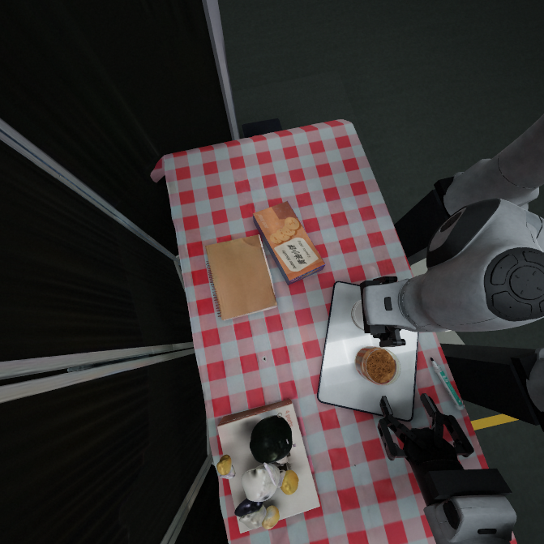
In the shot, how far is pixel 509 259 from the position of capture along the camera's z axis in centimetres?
21.2

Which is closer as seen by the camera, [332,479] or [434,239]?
[434,239]

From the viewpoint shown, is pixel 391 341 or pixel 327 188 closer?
pixel 391 341

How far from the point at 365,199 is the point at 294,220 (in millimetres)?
233

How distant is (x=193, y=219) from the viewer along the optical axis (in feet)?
2.131

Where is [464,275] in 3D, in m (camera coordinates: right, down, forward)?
(0.201, 0.004, 0.233)

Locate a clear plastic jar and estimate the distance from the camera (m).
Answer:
(370, 366), 0.489 m

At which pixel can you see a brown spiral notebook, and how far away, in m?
(250, 282), 0.585 m

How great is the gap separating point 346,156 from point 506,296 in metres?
0.617

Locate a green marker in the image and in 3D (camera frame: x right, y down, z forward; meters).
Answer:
(442, 379), at (0.404, 0.255, 0.516)

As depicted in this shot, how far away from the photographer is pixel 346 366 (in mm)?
533

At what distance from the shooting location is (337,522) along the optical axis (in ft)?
1.484

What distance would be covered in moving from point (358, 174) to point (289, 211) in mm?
262

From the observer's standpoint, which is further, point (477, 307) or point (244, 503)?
point (244, 503)

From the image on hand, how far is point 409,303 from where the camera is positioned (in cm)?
31.9

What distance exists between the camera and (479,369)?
24.46 inches

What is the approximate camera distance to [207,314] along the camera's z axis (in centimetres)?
57.5

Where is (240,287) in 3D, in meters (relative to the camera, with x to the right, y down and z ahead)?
(-0.084, 0.041, 0.582)

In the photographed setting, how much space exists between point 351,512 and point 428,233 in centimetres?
76.7

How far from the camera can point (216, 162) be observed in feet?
2.294
